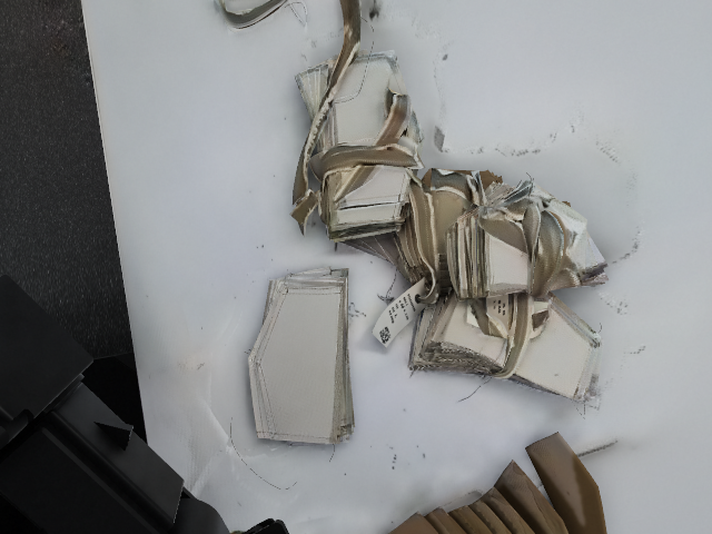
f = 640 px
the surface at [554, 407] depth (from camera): 72.4cm.
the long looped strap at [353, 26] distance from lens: 69.6cm.
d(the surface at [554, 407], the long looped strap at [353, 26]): 47.7cm.
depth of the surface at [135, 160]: 70.7cm.
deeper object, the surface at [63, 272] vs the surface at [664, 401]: The surface at [63, 272].
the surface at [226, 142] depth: 71.6cm.
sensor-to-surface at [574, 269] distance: 66.0cm.
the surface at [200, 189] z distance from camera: 71.1cm.
